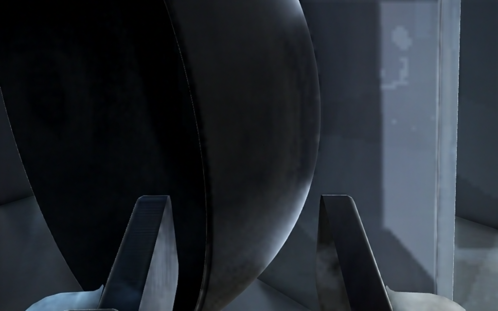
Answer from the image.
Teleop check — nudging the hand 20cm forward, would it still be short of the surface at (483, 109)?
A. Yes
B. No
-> B
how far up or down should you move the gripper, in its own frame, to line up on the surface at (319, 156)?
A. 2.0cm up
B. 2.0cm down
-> B
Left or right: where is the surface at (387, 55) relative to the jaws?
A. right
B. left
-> A
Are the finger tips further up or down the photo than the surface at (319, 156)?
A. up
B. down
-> B
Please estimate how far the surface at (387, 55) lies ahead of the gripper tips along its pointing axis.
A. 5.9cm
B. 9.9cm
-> A
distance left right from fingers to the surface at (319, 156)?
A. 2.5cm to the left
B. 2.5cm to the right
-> B
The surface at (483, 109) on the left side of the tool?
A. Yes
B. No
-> B
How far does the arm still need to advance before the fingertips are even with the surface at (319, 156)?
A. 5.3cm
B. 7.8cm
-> B
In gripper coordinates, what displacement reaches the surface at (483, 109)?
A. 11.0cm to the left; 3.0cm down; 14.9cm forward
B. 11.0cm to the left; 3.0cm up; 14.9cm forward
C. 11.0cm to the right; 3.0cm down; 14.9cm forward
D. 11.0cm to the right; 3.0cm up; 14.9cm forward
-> C
